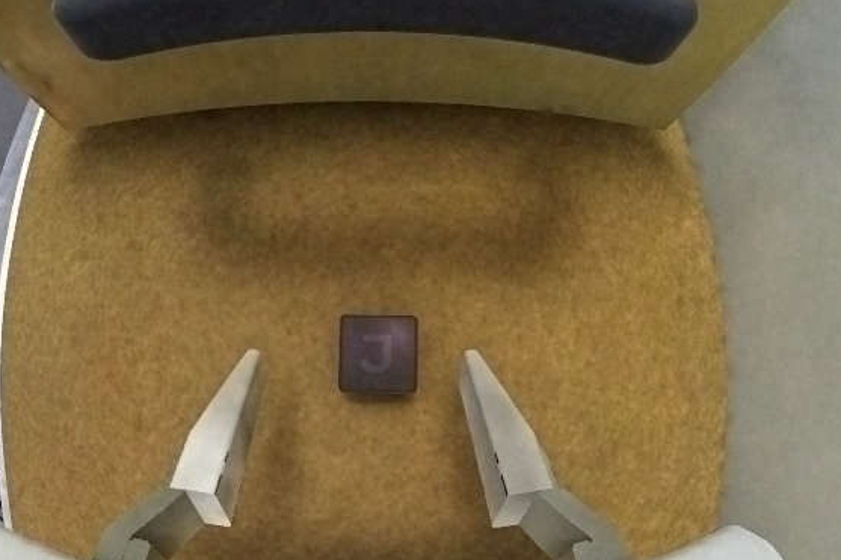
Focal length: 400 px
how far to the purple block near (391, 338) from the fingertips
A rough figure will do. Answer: 2 cm, roughly.
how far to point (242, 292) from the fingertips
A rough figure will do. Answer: 9 cm, roughly.
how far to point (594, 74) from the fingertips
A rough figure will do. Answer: 18 cm, roughly.
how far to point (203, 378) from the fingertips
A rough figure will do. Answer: 9 cm, roughly.
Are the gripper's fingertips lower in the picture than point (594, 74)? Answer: Yes.
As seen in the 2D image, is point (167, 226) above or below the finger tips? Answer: Point (167, 226) appears above the finger tips in the 2D image.
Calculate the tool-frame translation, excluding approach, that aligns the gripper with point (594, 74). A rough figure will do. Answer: Shift 12 cm to the right and 11 cm up.
